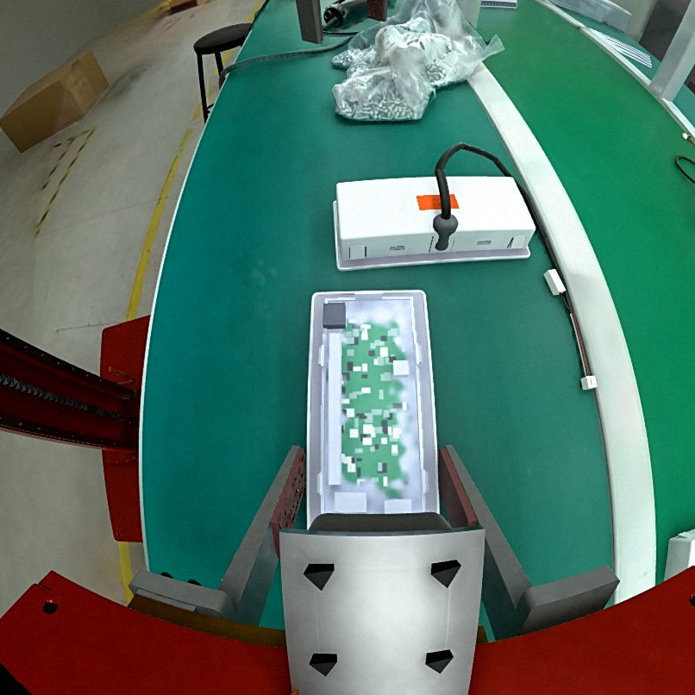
> From where this photo was taken, how far away is pixel (273, 157)? Tell me briefly.
It's 266 millimetres away.
> Where along the depth axis is the white housing at (410, 202), counting from the camera? Tell me briefly.
Estimated at 205 millimetres.
> Distance of pixel (689, 111) from the lens? Tell me briefly.
Pixel (689, 111) sits about 323 millimetres away.
> Depth estimate for pixel (515, 104), please. Tell me briefly.
Roughly 292 millimetres from the viewpoint.
> Depth ordering question: pixel (104, 263) in front of pixel (239, 281) relative to the camera? Write 1 for yes and 0 for no.
0
> Distance of pixel (297, 339) from camera < 380 millimetres? Write 1 for yes and 0 for no.
1
> how far away is pixel (642, 345) from the camera in this shot
Tell me briefly.
Its depth is about 195 millimetres.
